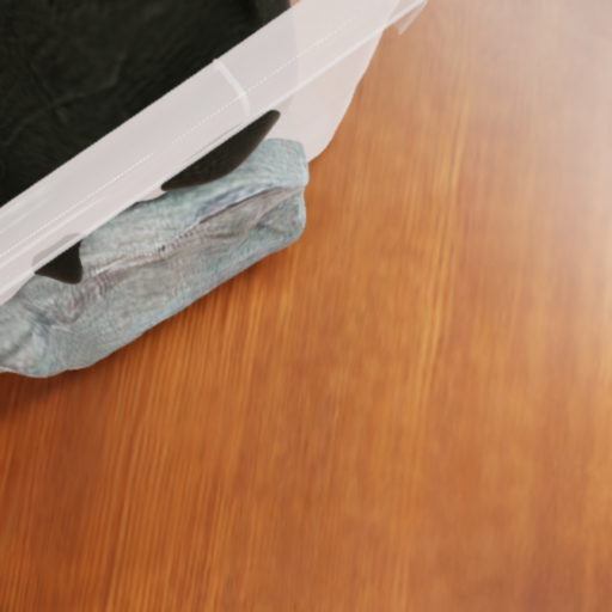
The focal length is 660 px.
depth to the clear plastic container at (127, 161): 0.105 meters
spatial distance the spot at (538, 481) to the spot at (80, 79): 0.199 meters
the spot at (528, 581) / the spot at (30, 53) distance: 0.227 meters
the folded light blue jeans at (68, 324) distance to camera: 0.186 meters
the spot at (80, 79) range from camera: 0.147 meters
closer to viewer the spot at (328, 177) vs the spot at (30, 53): the spot at (30, 53)
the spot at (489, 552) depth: 0.235 meters
